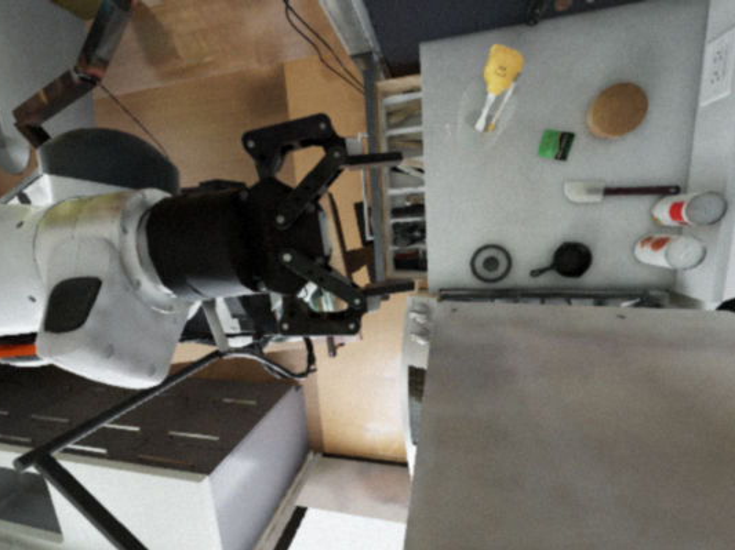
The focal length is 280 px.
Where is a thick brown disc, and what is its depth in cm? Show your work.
Location: (608, 106)
Edge pixels: (600, 93), (635, 129)
Size in pixels = √((635 - 600)² + (129 - 93)²) = 50 px
Physical size ≈ 11.7 cm
Distance = focal length × physical size / size in pixels = 280 × 11.7 / 50 = 65.5 cm
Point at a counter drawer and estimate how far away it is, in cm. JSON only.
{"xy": [381, 262], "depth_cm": 92.6}
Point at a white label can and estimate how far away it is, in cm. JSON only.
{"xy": [687, 259], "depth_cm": 62.2}
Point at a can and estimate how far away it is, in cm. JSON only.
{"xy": [672, 206], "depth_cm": 64.4}
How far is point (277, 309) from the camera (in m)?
1.126
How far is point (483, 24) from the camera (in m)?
0.691
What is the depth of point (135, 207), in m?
0.174
